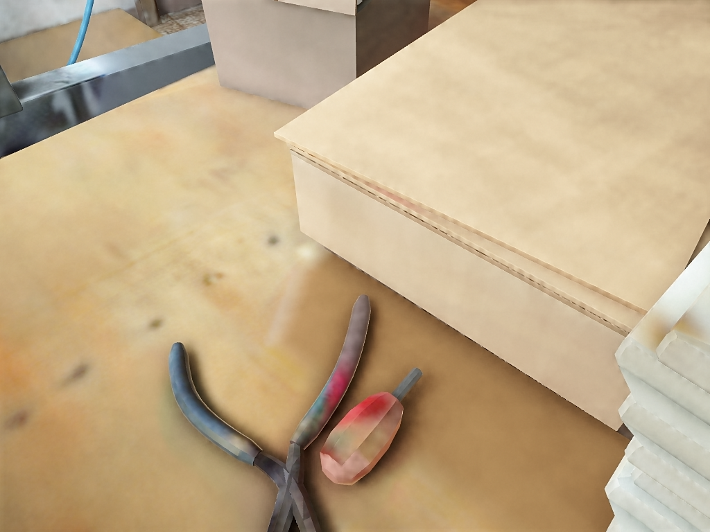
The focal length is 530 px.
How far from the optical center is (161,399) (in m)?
0.273

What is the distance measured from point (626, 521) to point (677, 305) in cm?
8.2

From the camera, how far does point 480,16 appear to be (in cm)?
38.1

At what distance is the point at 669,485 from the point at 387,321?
0.161 meters

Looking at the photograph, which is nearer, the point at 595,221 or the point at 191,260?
the point at 595,221

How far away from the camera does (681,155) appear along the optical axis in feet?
0.878

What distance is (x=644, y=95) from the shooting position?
1.006 feet

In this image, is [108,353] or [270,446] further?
[108,353]

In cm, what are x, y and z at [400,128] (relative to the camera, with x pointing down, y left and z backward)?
(-7.5, -2.5, -28.7)

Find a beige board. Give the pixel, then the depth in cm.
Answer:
(496, 251), 22.9 cm

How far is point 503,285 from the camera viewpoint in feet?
0.772

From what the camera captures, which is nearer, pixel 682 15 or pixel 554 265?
pixel 554 265

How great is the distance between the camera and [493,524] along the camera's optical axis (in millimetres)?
231

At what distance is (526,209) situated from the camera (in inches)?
9.52

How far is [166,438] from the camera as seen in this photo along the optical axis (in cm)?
25.9

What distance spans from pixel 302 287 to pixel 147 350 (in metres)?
0.094

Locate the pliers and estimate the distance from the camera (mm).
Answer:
[304, 517], 224 mm

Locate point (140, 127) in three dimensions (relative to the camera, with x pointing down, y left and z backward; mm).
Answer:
(-115, 179, -442)

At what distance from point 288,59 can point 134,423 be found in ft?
0.993
